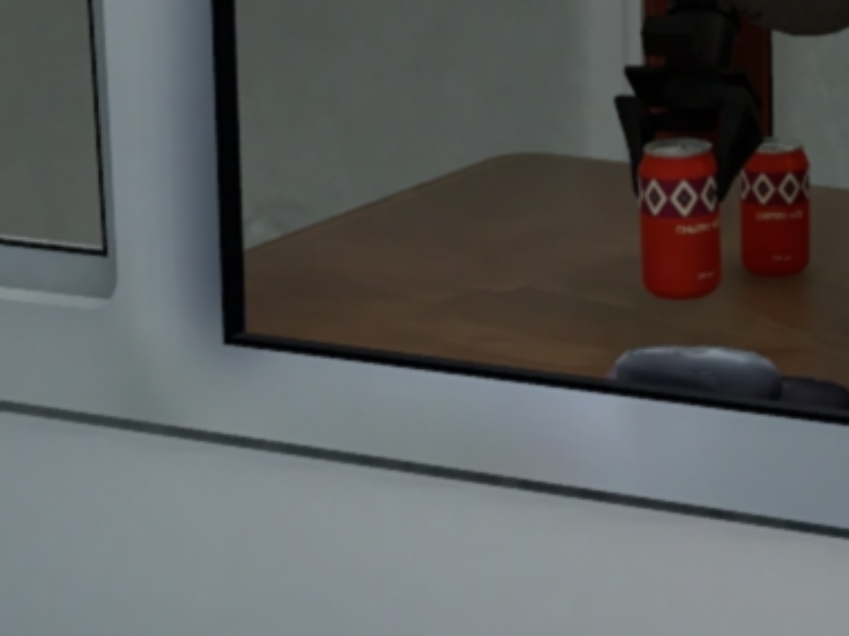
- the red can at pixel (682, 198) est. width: 6 centimeters
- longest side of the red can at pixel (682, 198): 13 centimeters
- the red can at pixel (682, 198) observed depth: 446 centimeters
